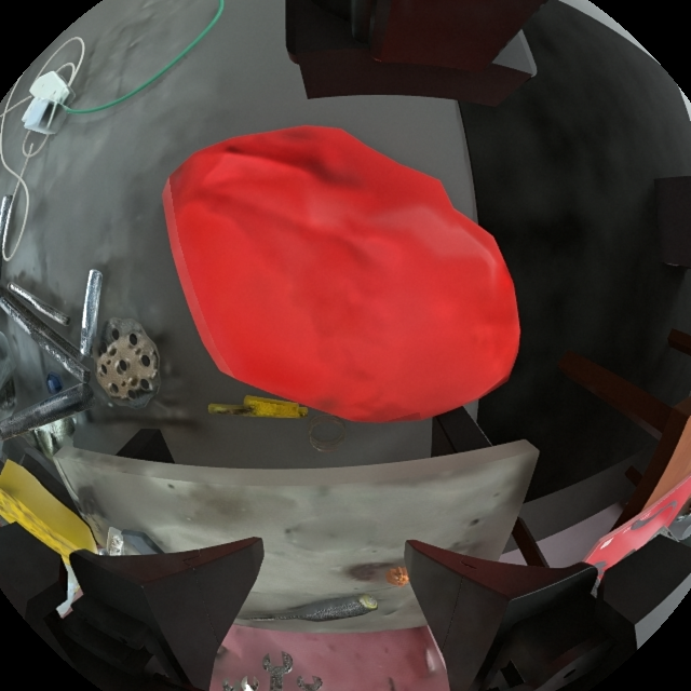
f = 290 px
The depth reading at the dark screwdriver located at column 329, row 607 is 245 millimetres.
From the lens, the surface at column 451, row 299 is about 213 millimetres away.
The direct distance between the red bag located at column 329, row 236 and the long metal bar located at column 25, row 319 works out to 530 millimetres.
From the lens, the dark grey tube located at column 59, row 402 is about 252 millimetres away.
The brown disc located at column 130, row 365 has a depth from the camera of 291 millimetres.
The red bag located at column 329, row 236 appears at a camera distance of 193 millimetres.
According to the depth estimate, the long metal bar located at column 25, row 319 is 271 millimetres from the camera.
